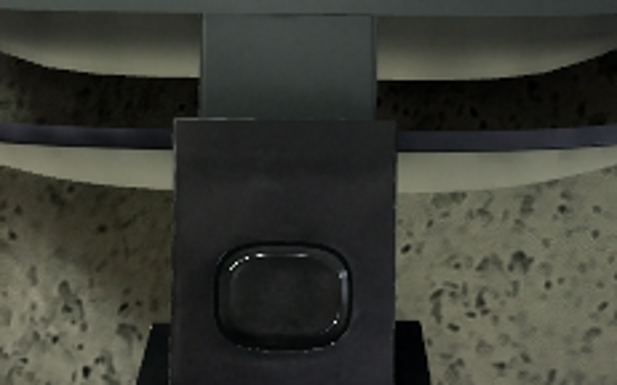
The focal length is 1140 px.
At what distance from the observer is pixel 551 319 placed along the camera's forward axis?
31.6 cm

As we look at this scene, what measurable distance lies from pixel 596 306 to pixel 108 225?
0.138m

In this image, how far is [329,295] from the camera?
163 mm

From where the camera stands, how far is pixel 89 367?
31.6 cm

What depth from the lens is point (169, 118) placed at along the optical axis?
31.9 cm

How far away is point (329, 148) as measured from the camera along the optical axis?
0.164 meters

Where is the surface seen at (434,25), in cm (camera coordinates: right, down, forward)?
(2.1, -2.8, 19.0)

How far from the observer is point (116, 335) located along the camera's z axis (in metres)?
0.316

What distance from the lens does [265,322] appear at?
163mm

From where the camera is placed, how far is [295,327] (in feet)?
0.535

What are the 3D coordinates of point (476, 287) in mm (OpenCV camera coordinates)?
(47, 26, 317)

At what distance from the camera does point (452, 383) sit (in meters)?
0.316

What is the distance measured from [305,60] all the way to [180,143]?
27 mm

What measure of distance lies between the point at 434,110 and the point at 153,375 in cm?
16.0

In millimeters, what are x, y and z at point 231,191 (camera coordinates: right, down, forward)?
(-11, 0, 164)

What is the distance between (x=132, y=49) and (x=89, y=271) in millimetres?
103
